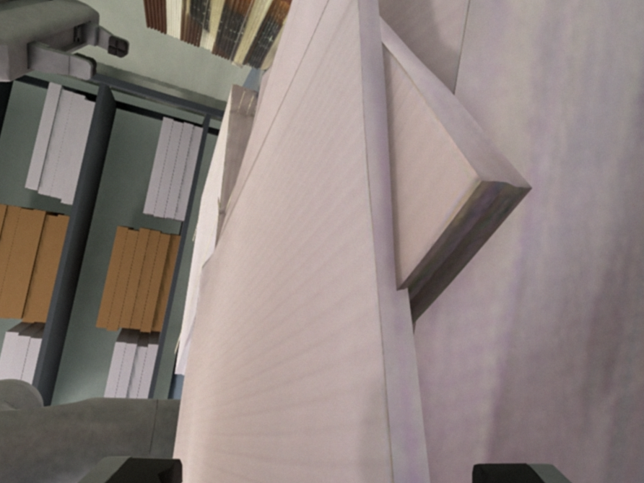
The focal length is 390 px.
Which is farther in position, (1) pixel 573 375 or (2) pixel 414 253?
(1) pixel 573 375

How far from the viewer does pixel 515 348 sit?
0.13 metres

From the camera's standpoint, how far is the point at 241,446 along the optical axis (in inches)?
6.64

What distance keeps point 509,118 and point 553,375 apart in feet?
0.28

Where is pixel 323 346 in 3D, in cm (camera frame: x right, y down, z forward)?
(0.0, 3.0, 11.1)

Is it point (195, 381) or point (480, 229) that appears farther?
point (195, 381)

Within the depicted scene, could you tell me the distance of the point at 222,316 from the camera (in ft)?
0.95

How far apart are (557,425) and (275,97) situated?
265mm

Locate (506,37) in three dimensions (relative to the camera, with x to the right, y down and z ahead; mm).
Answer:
(59, -65, 122)

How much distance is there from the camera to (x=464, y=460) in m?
0.12

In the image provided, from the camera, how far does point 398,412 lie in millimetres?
80

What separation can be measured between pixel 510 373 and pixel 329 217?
76mm

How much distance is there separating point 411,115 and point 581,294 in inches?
3.56

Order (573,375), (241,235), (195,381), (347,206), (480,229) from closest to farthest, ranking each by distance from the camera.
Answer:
(480,229)
(347,206)
(573,375)
(241,235)
(195,381)

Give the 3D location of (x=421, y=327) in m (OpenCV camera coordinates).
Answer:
(0.030, 0.025, 0.117)

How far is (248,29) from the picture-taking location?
37.00 inches

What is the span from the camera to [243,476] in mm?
157

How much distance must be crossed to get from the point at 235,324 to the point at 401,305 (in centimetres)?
16.9

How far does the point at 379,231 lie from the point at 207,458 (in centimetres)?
20.0

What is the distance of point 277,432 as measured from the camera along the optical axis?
0.433ft

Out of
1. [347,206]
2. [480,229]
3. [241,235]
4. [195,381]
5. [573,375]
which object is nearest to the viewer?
[480,229]

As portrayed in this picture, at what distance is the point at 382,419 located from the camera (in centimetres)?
8.1

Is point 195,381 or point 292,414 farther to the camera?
point 195,381
